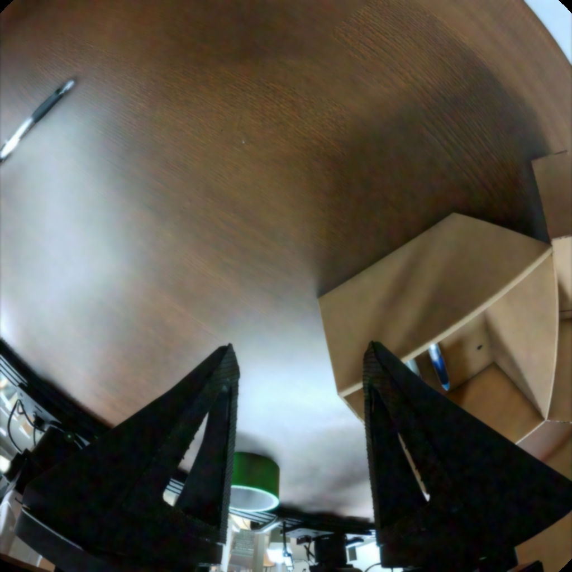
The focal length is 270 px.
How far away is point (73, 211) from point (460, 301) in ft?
0.94

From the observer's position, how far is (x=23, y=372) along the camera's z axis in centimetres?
24.7

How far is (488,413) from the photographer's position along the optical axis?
198 mm

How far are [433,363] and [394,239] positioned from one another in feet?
0.41

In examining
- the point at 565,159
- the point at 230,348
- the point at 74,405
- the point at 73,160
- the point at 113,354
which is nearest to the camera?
the point at 230,348

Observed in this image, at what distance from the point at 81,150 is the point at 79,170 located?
17 millimetres

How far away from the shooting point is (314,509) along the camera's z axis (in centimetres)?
36.9

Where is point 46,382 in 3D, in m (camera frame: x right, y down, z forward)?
(-0.343, 0.138, 0.266)

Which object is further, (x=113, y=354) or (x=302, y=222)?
(x=113, y=354)

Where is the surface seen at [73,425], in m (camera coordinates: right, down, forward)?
(-0.287, 0.188, 0.255)

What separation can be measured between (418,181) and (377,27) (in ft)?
0.41

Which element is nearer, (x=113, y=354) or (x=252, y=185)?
(x=252, y=185)

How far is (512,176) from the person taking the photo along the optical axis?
0.541 feet

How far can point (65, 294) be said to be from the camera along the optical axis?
0.21 m

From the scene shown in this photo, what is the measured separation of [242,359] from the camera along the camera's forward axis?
0.23 metres

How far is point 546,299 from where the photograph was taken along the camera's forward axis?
0.358 ft

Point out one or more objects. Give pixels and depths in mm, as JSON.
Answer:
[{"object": "blue pen", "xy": [438, 363], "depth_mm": 218}]

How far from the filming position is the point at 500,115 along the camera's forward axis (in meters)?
0.14
